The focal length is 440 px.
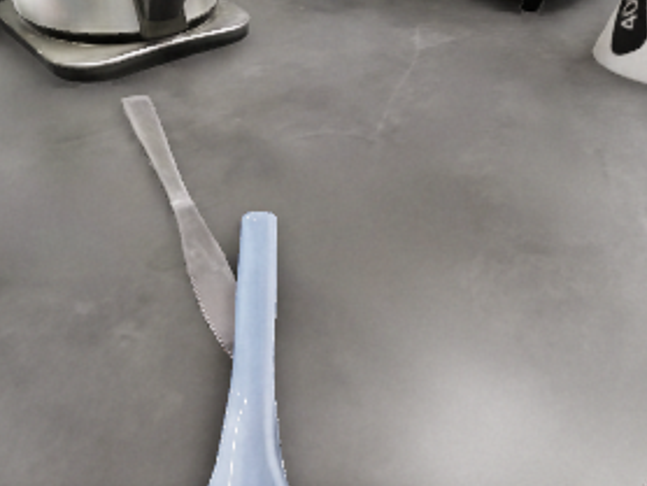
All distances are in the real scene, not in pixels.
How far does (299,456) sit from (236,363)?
0.123 ft

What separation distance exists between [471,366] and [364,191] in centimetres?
10.9

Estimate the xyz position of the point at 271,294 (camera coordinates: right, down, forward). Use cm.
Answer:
(-2.4, 2.3, 17.7)

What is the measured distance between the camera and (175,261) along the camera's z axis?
7.68 inches

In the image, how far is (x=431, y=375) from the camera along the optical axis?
16.8 cm

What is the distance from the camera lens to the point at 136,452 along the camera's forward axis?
13.4 cm

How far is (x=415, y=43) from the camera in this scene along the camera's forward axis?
1.301 feet

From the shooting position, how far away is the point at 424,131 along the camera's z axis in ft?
0.97

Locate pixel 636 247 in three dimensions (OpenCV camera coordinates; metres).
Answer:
(0.149, 0.006, 0.233)

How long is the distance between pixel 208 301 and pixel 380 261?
81 millimetres

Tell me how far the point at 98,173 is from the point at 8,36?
0.21 meters

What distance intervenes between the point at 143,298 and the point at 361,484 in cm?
11.2

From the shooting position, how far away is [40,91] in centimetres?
29.1

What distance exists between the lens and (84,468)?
12.8cm

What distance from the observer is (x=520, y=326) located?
0.19 m

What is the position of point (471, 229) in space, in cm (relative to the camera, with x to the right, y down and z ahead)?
(7.0, -0.3, 23.1)

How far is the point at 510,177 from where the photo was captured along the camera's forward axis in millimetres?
266
